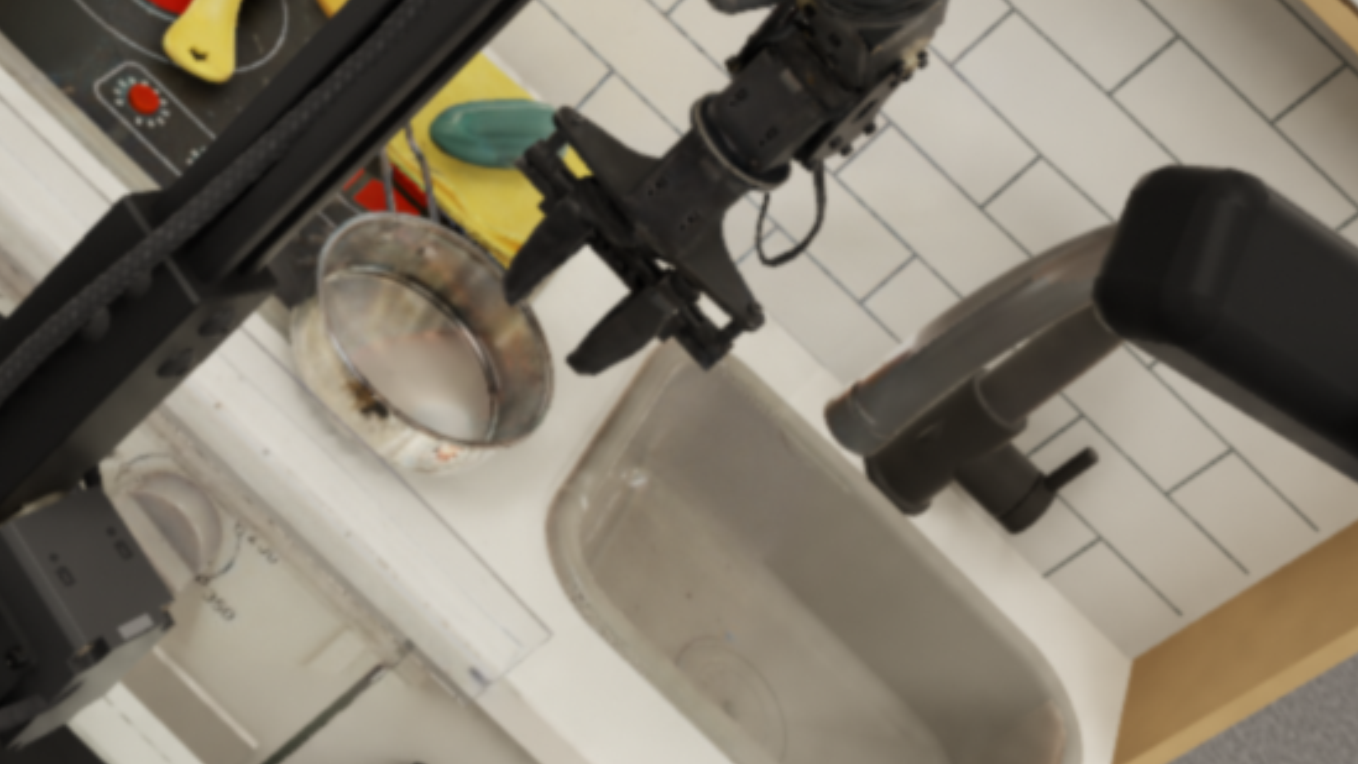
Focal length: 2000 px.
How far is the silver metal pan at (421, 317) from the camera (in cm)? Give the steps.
Physical size: about 9.7 cm
Opposite edges: (339, 225), (490, 454)
Size in pixels = sqrt((490 - 339)^2 + (454 - 225)^2) = 274 px
Distance = focal length * physical size / size in pixels = 2000 * 9.7 / 274 = 70.8 cm
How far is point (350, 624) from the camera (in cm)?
69.5
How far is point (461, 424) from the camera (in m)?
0.720
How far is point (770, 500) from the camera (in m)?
0.867
